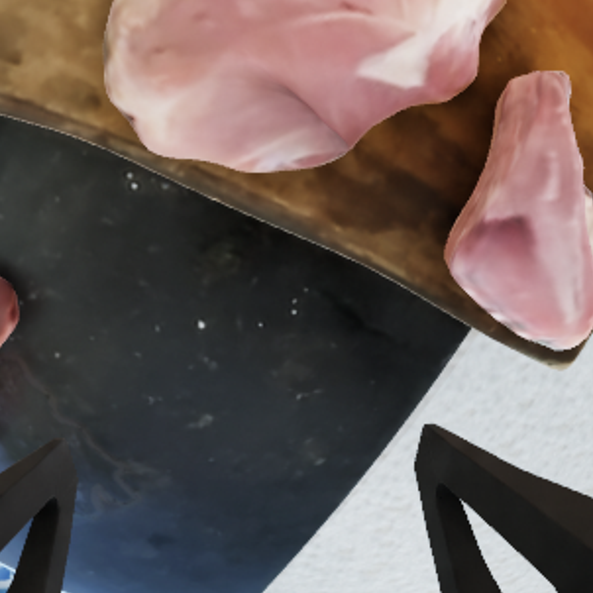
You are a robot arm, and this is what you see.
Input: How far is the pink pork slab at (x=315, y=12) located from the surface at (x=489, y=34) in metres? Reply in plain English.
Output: The distance separating the pink pork slab at (x=315, y=12) and the surface at (x=489, y=34) is roughly 0.073 m.
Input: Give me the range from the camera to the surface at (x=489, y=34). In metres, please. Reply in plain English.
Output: The distance between the lens and the surface at (x=489, y=34) is 0.152 m.
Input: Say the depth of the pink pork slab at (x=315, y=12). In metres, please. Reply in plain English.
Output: Measured from the camera, the pink pork slab at (x=315, y=12) is 0.120 m away.
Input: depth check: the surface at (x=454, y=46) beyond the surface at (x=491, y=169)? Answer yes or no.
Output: No
